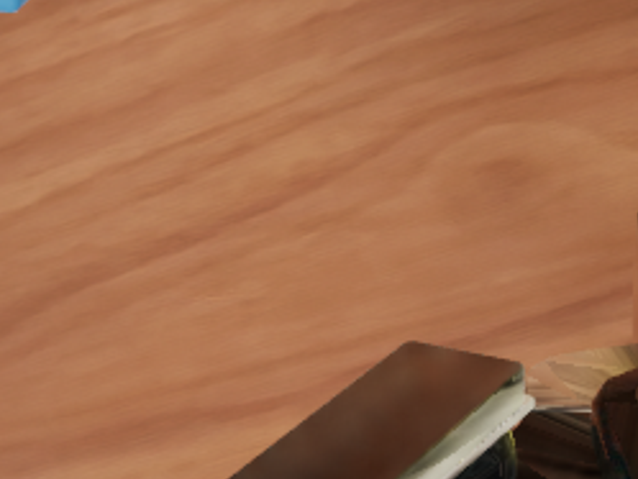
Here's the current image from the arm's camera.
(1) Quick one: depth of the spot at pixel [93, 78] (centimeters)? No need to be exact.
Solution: 24 centimeters
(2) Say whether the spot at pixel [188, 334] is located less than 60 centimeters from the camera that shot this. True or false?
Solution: True
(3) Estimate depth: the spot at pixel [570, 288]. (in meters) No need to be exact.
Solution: 0.24 meters
